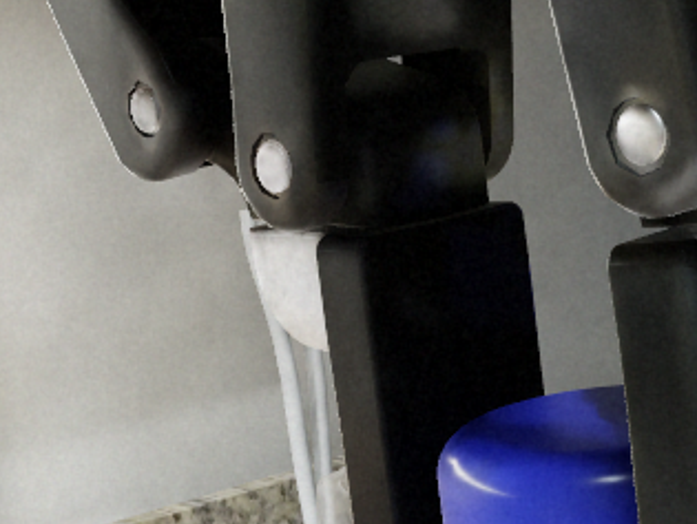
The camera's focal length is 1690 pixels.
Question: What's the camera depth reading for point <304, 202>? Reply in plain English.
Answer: Roughly 15.0 cm from the viewpoint.

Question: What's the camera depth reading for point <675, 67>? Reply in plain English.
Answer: Roughly 11.7 cm from the viewpoint.

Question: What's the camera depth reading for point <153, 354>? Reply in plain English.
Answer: Roughly 109.6 cm from the viewpoint.

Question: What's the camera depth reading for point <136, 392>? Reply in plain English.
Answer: Roughly 108.7 cm from the viewpoint.

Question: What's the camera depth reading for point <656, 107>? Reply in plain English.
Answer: Roughly 11.9 cm from the viewpoint.

